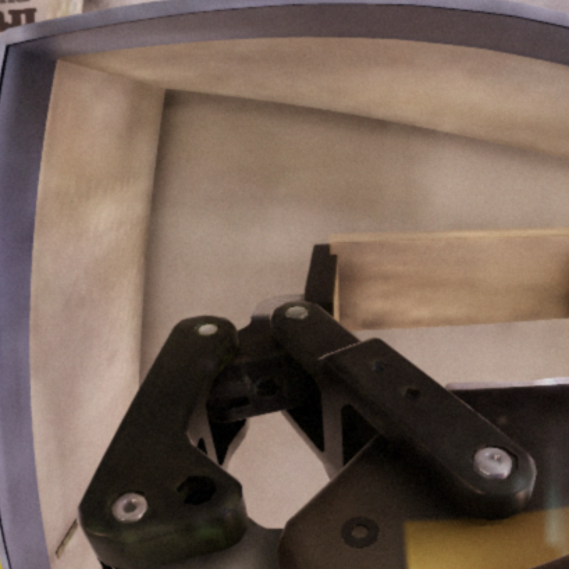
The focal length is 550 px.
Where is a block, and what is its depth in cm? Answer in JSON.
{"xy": [416, 281], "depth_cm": 15.1}
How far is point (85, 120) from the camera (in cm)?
13.1
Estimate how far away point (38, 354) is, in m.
0.13
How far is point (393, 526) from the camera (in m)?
0.07
